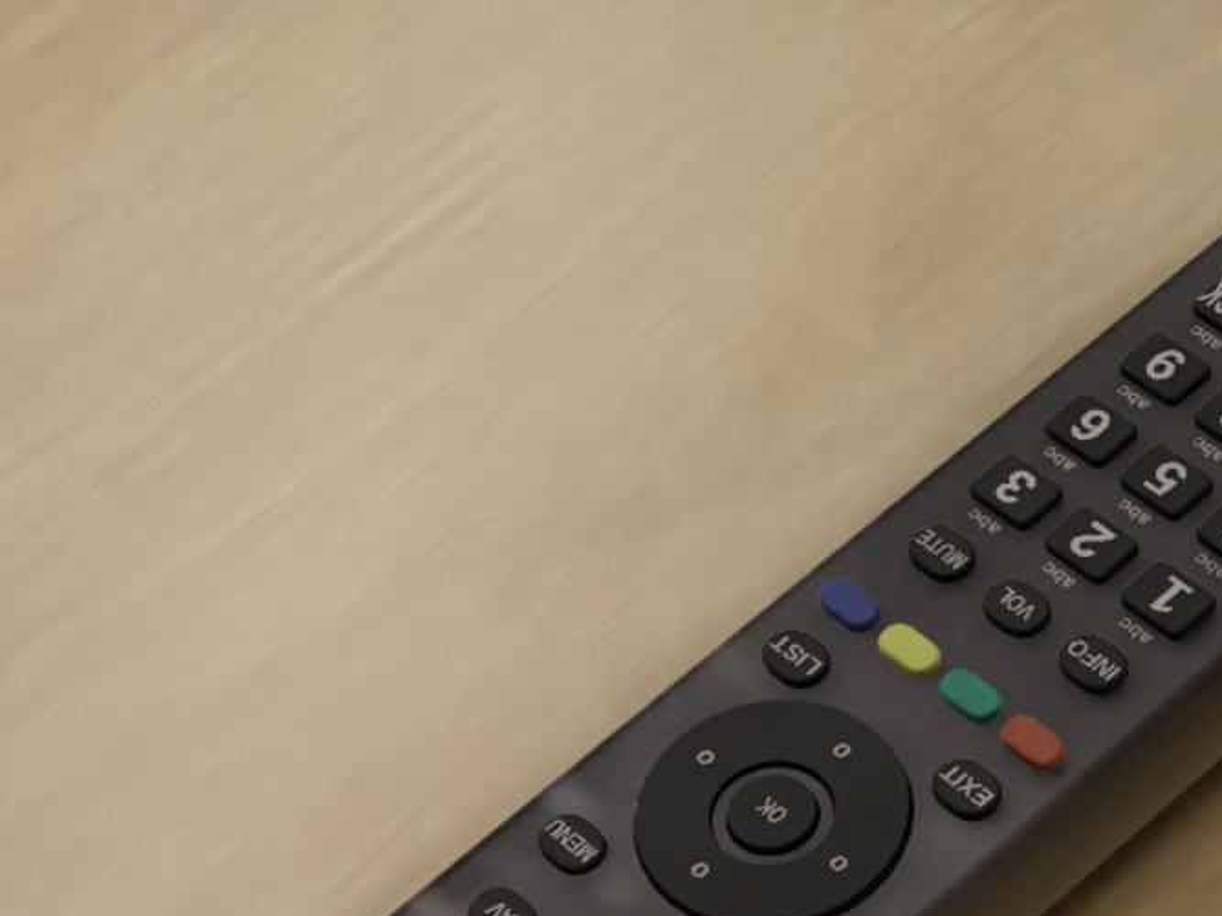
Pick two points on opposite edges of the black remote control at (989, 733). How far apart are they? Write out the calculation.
Real span ≈ 4.8 cm
Edge pixels: (837, 547), (1097, 865)
Span in the image = √((1097 − 837)² + (865 − 547)²) = 411 px
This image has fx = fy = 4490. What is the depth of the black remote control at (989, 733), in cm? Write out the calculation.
Distance from the camera = focal length × real span ÷ span in the image = 4490 × 4.8 ÷ 411 = 52.4 cm
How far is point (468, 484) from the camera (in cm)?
57.0
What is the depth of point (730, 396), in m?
0.574
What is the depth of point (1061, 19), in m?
0.608
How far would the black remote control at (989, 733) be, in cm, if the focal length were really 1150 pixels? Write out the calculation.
Distance from the camera = focal length × real span ÷ span in the image = 1150 × 4.8 ÷ 411 = 13.4 cm
